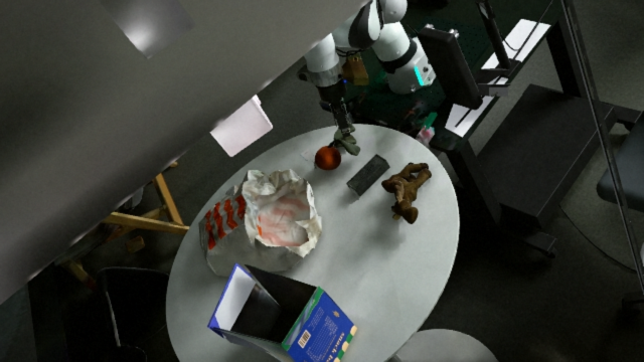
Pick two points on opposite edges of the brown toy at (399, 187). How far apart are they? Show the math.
Actual size ≈ 10.3 cm
Opposite edges: (382, 182), (417, 193)
Apparent size = √((417 - 382)² + (193 - 182)²) = 37 px
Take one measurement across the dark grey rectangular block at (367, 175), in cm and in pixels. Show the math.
Actual size ≈ 13.1 cm
Opposite edges: (352, 191), (384, 158)
Apparent size = √((384 - 352)² + (191 - 158)²) = 46 px
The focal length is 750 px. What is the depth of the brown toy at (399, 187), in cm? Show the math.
Distance = focal length × actual size / apparent size = 750 × 10.3 / 37 = 208.8 cm
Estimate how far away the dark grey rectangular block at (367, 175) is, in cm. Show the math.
Distance = focal length × actual size / apparent size = 750 × 13.1 / 46 = 213.6 cm
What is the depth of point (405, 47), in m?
2.30
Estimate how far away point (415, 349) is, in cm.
297.5
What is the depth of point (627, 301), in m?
2.62
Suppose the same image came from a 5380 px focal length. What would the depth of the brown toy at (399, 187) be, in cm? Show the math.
Distance = focal length × actual size / apparent size = 5380 × 10.3 / 37 = 1497.7 cm
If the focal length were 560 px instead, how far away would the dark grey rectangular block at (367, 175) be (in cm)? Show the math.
Distance = focal length × actual size / apparent size = 560 × 13.1 / 46 = 159.5 cm
